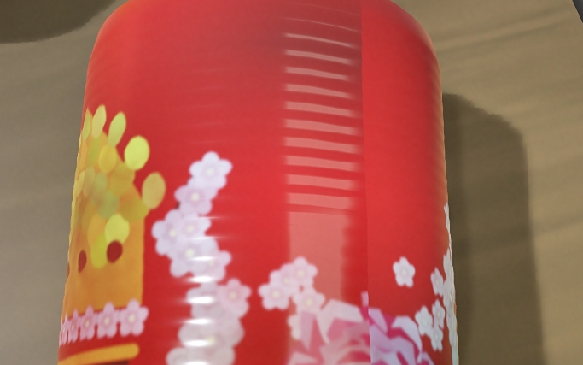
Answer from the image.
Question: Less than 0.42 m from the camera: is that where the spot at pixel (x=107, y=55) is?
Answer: Yes.

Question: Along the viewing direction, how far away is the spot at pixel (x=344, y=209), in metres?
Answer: 0.165 m from the camera.

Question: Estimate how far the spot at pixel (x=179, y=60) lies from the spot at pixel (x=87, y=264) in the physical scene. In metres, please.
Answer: 0.054 m

